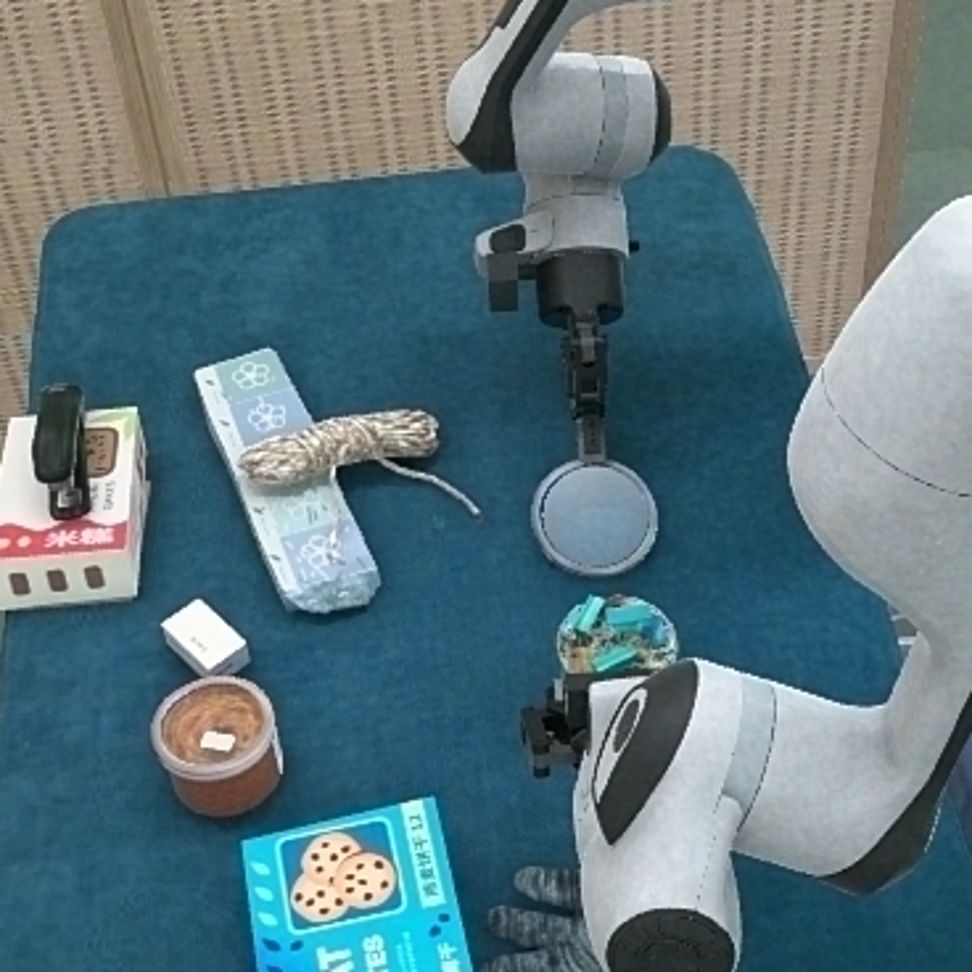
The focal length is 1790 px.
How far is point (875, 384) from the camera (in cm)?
78.4
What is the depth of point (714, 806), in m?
0.948
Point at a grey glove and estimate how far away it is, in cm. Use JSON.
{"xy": [558, 970], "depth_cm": 121.7}
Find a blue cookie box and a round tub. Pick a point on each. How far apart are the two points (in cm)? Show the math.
Blue cookie box: pixel (357, 968), depth ≈ 117.7 cm
Round tub: pixel (260, 780), depth ≈ 130.9 cm
Difference in the image plane ≈ 13.1 cm
Depth difference = 130.9 − 117.7 = 13.2 cm
Straight-line distance = √(difference in the image plane² + depth difference²) = √(13.1² + 13.2²) = 18.6 cm
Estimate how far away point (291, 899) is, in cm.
121.3
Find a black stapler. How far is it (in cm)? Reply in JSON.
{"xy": [69, 492], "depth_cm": 146.2}
